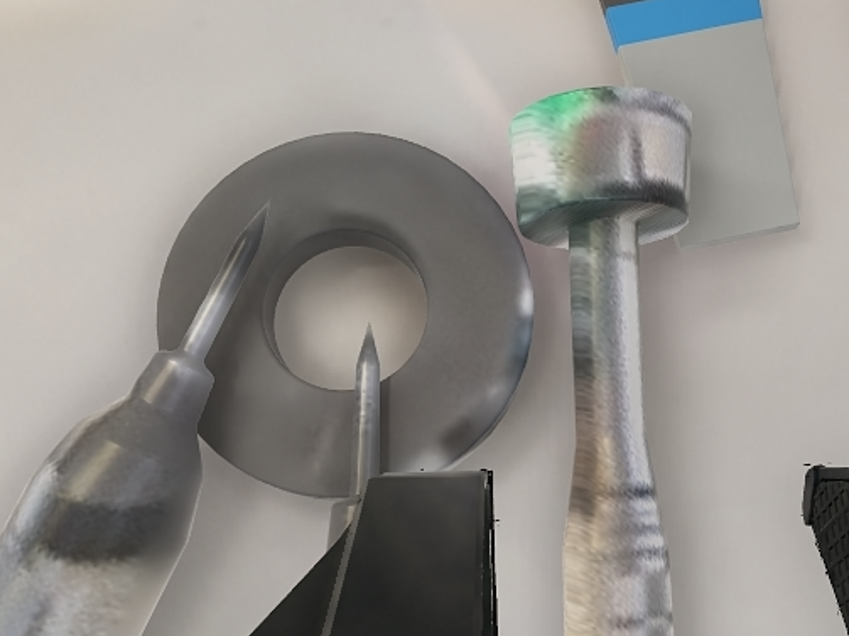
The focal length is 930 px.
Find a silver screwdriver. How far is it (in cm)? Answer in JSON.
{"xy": [34, 608], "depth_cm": 10.2}
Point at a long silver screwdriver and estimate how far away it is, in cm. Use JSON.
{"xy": [616, 177], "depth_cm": 10.8}
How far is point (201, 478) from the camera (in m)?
0.114
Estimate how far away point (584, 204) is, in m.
0.110
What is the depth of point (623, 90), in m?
0.109
